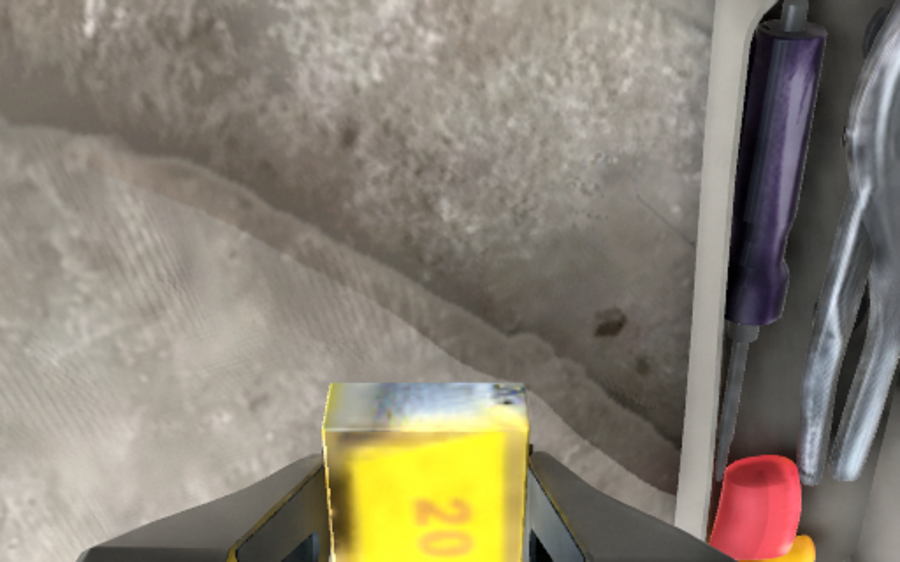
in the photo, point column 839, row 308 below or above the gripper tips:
above
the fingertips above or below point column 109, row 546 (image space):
above
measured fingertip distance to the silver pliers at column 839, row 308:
154 millimeters
